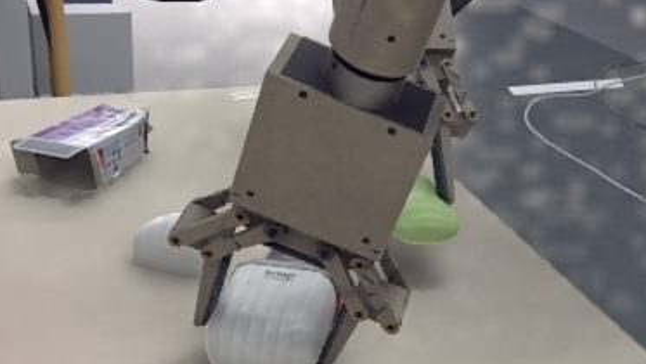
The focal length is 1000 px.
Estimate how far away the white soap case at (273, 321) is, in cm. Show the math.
Physical size ≈ 6.5 cm
Edges: (220, 297), (323, 344)
Apparent size = √((323 - 220)² + (344 - 297)²) = 113 px
Depth = focal length · physical size / apparent size = 1000 · 6.5 / 113 = 57.5 cm
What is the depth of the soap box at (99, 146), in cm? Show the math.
Physical size ≈ 10.8 cm
Edges: (33, 173), (150, 126)
Apparent size = √((150 - 33)² + (173 - 126)²) = 126 px
Depth = focal length · physical size / apparent size = 1000 · 10.8 / 126 = 85.7 cm
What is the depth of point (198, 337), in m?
0.61
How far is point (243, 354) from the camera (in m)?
0.55
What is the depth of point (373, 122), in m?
0.45
